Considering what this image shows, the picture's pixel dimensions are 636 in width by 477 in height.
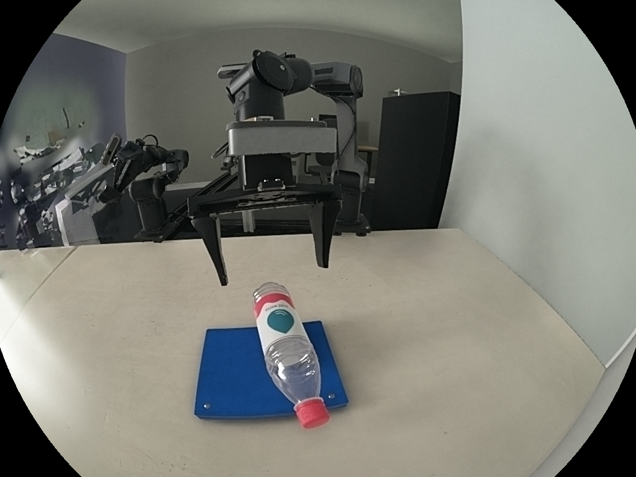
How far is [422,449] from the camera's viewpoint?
176 mm

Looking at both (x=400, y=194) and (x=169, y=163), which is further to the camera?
(x=400, y=194)

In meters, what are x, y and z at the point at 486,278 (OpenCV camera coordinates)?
(0.435, 0.104, 0.484)

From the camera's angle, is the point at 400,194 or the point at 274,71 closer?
the point at 274,71

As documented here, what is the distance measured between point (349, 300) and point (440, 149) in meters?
0.697

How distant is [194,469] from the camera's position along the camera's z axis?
0.459 feet

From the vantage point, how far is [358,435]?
0.205 meters

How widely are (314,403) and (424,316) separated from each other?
28.2 cm

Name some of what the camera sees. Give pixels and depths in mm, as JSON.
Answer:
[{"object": "water bottle", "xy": [275, 310], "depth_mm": 294}]

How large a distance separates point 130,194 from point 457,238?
1.016m

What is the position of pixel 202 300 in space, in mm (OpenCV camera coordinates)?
(-222, 119, 396)

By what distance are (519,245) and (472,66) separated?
0.635 m

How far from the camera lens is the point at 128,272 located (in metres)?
0.437

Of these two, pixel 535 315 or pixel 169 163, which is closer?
pixel 535 315

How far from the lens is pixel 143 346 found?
27.9 cm

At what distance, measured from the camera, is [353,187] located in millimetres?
613

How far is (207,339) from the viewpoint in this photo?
30.4 centimetres

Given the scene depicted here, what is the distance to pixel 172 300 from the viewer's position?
384 mm
